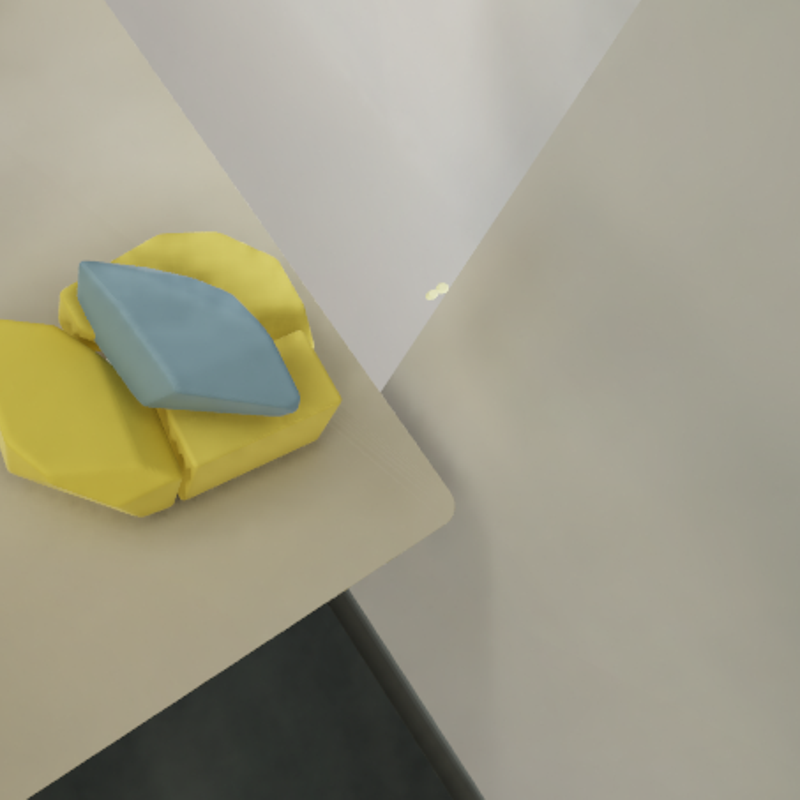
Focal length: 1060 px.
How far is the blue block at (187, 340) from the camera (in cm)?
54.2
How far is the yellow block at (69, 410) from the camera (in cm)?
54.8
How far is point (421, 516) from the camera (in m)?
0.62
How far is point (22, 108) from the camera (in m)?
0.71
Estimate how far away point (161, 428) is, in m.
0.56
